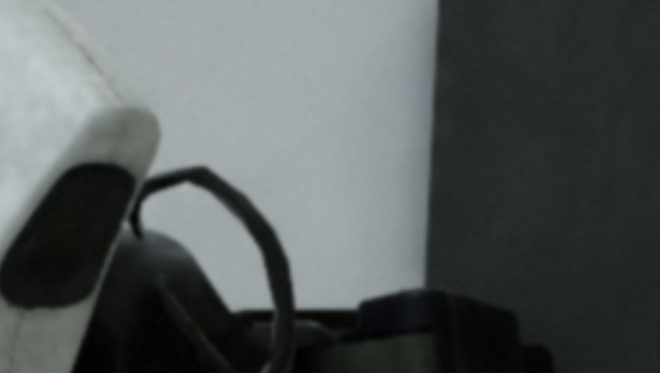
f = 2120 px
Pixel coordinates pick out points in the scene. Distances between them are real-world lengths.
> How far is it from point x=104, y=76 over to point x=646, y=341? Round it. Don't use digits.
twenty-four centimetres
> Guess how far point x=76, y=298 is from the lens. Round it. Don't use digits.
forty-one centimetres
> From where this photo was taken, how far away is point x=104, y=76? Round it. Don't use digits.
forty centimetres
